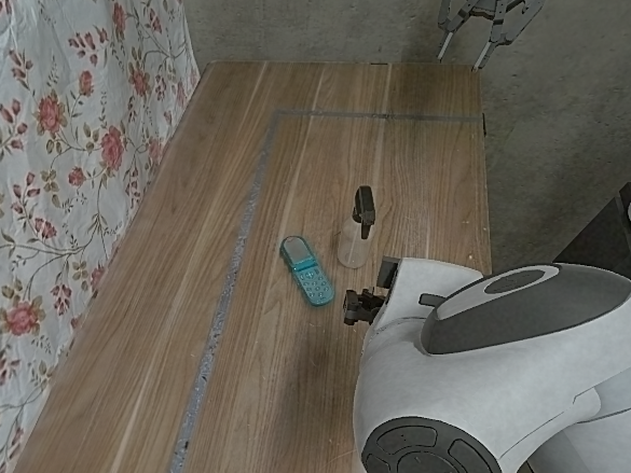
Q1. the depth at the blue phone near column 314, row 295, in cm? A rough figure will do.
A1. 75 centimetres

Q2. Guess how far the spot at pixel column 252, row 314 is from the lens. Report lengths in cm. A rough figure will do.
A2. 74 centimetres

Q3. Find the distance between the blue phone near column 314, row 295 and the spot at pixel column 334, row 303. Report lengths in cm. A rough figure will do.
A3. 4 centimetres

